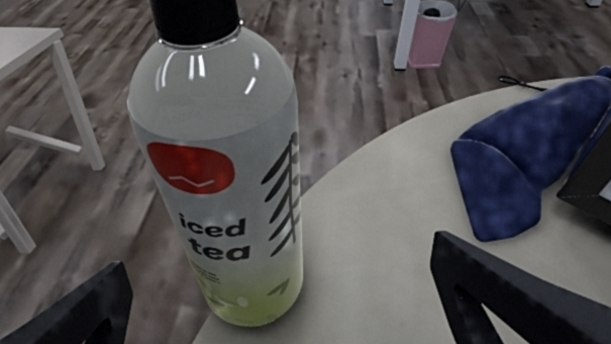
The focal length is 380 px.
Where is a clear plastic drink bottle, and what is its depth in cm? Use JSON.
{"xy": [226, 170], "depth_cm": 14.9}
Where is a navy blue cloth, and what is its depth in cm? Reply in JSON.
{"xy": [484, 154], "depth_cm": 34.2}
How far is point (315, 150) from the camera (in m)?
1.41
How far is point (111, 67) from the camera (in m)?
1.86
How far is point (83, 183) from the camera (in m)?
1.33
